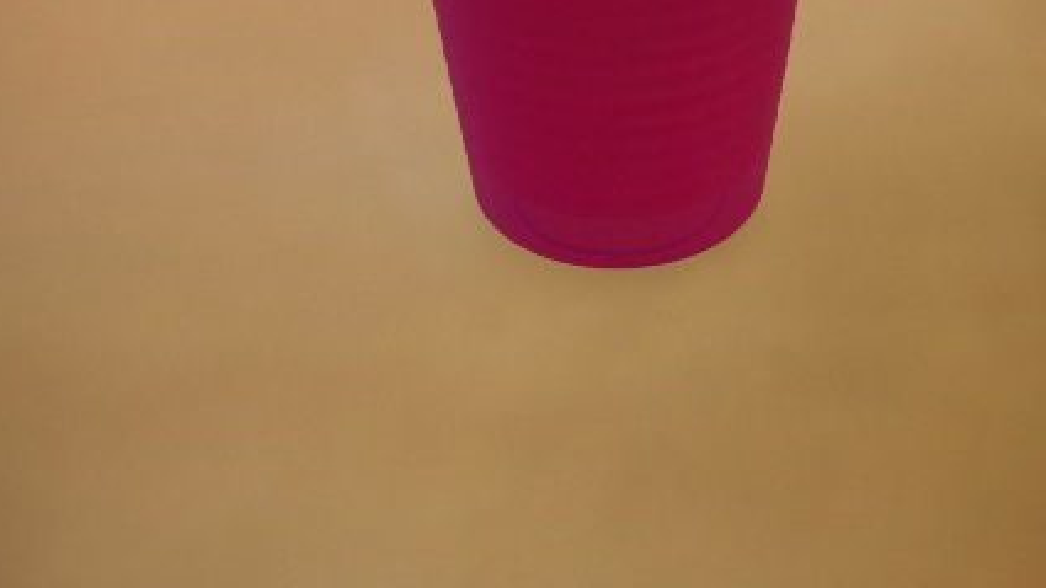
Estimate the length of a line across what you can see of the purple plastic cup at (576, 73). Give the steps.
Physical span ~ 5.8 cm
Opposite edges: (448, 73), (784, 73)
Apparent span = 784 - 448 = 336 px
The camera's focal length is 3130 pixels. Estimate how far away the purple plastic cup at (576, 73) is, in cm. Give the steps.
Distance from the camera = focal length * physical span / apparent span = 3130 * 5.8 / 336 = 54.0 cm
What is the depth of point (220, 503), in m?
0.502
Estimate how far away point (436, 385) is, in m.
0.525
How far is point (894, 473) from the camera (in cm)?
49.9
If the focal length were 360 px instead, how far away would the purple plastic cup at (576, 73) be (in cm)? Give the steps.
Distance from the camera = focal length * physical span / apparent span = 360 * 5.8 / 336 = 6.2 cm
